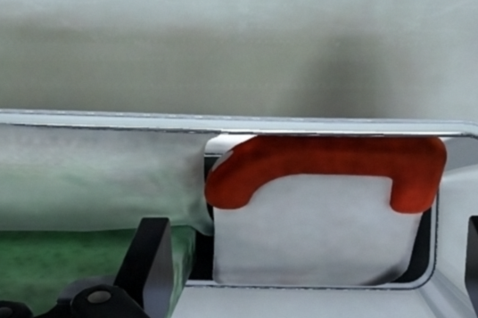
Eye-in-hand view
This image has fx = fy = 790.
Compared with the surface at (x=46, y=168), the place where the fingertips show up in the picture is lower.
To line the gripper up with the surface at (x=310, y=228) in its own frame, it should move 0.1 inches left and 0.7 inches down.
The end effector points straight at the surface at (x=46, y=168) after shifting 3.1 inches left and 0.5 inches up.
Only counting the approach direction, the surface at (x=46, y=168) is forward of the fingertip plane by 0.7 inches.
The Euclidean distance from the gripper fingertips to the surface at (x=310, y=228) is 1.7 inches.
